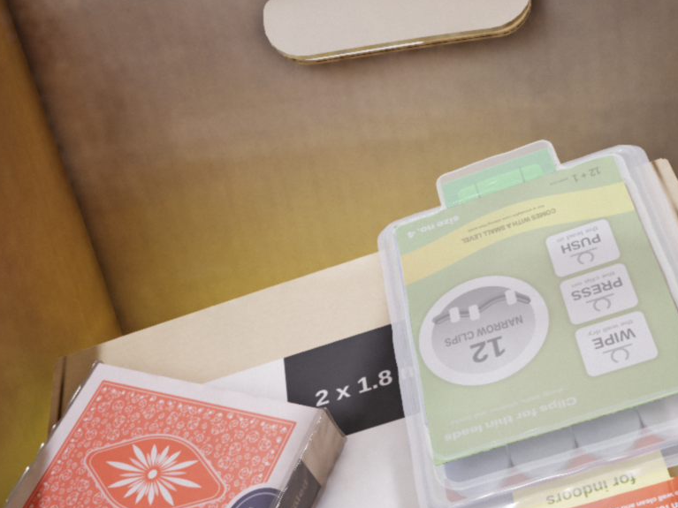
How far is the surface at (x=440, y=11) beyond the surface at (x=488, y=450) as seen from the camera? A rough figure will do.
12 centimetres.
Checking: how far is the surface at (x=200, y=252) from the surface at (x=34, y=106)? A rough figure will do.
9 centimetres.
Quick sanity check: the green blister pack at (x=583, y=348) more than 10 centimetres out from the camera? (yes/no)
Yes.
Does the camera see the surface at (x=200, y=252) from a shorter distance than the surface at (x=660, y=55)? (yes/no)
No.
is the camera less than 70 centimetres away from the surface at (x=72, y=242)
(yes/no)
Yes.
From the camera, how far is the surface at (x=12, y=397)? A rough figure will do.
39 centimetres.
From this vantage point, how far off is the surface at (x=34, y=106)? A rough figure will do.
44 centimetres.
